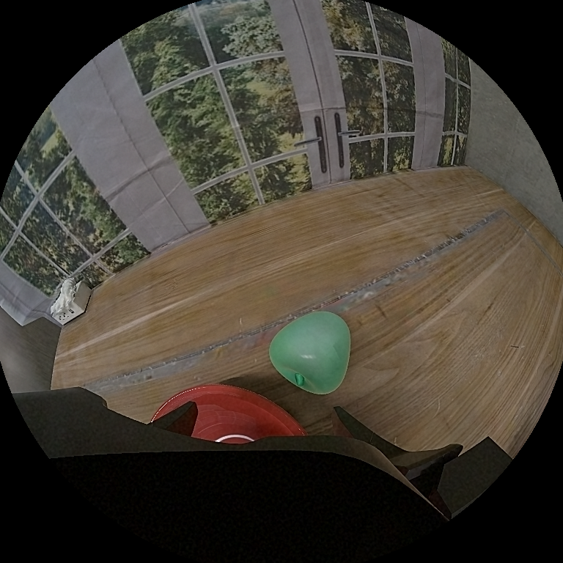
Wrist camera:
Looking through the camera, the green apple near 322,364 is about 13.2 cm away.
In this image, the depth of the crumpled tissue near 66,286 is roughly 28.7 cm.
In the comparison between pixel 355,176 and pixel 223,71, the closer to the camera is pixel 223,71.
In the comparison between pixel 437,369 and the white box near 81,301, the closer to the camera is pixel 437,369.
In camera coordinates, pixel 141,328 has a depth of 26.1 cm.
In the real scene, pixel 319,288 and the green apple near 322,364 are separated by 13.0 cm, point to point.
